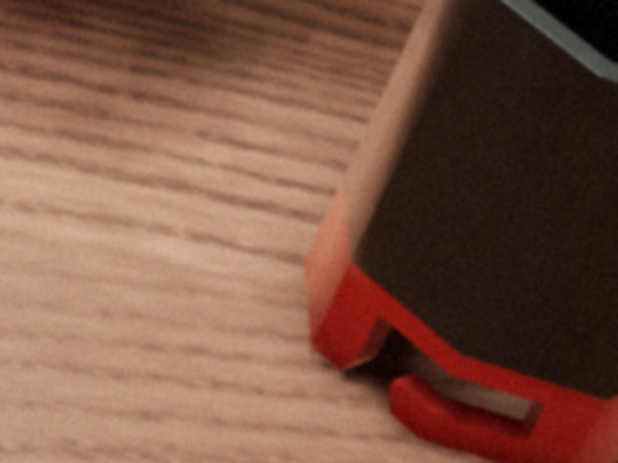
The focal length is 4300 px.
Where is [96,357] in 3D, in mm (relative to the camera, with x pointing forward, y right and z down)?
(424, -21, 12)

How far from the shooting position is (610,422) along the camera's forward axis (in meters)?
0.436

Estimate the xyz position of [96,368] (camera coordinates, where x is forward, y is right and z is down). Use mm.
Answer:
(422, -21, 13)

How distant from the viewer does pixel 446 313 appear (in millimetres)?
429

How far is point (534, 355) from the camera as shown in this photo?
42.9 cm

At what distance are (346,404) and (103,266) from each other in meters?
0.029

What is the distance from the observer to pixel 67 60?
472 mm

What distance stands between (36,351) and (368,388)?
0.124 ft

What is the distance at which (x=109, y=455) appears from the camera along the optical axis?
16.16 inches

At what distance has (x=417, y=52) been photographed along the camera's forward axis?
43.5 cm

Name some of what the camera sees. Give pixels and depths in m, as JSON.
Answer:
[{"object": "black hollow cylinder", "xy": [512, 136], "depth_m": 0.420}]

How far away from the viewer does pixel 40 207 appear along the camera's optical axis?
444 millimetres

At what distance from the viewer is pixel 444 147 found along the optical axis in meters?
0.425
